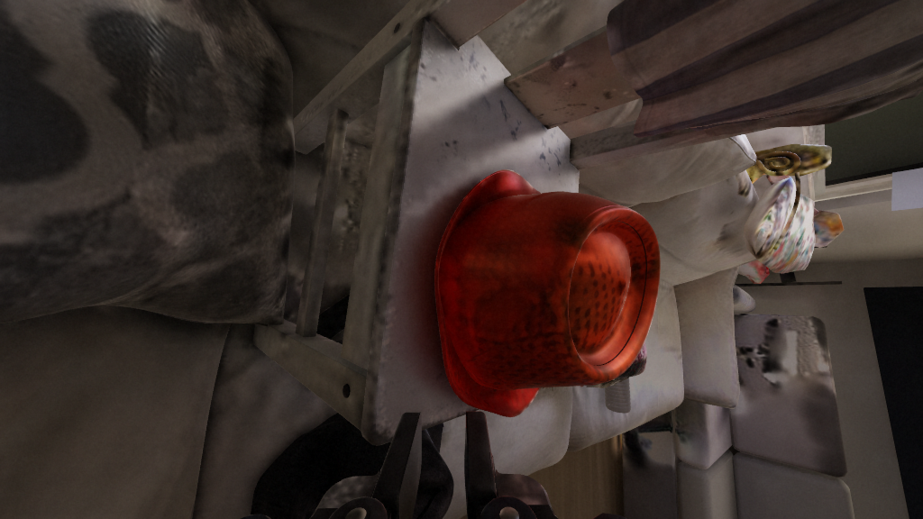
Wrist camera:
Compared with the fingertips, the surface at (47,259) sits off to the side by 17.8 cm left.
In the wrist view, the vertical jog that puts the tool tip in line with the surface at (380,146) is 14.5 cm up.
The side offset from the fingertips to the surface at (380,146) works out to 5.3 cm left.
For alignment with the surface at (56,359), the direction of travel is left.
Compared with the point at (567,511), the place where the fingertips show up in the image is higher.
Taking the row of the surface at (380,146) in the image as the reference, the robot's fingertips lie below it.
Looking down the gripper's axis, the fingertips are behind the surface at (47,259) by 2.5 cm.
